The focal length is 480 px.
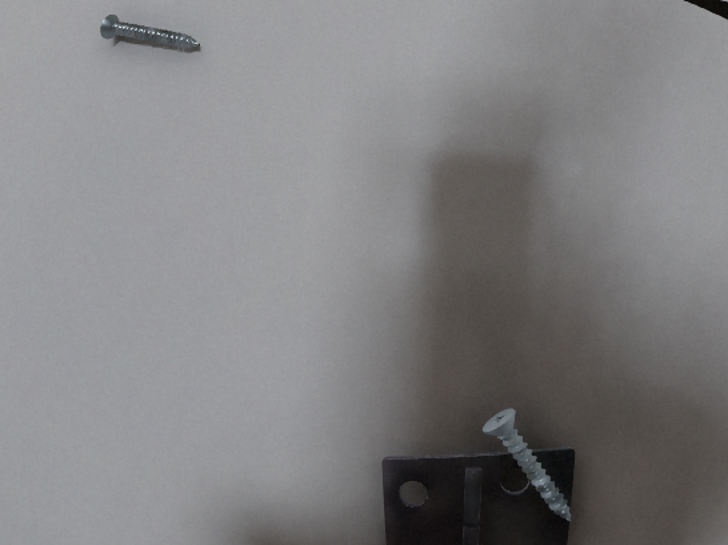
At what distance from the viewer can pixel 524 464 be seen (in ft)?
0.241

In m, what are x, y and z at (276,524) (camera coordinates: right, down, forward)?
(-0.021, 0.052, 0.090)

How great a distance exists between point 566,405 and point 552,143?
0.049 meters

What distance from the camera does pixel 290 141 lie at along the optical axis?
9.2cm

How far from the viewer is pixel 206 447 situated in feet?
0.308

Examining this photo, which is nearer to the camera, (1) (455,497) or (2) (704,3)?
(2) (704,3)

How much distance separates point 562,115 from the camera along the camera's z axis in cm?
8.1

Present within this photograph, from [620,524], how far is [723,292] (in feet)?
0.168

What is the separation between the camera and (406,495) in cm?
8.4

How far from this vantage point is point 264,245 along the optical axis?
9.2cm

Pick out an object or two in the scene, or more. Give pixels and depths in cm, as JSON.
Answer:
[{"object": "silver screw", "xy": [131, 29], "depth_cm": 10.0}]

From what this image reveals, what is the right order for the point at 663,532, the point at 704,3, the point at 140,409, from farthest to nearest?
the point at 140,409 → the point at 663,532 → the point at 704,3

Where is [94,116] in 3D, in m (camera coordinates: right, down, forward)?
(-0.071, -0.039, 0.106)

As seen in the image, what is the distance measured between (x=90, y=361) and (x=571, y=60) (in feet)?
0.411

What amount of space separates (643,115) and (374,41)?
0.056m

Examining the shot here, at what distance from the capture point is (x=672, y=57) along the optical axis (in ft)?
0.250

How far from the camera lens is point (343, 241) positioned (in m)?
0.089

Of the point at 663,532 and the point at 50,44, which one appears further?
the point at 50,44
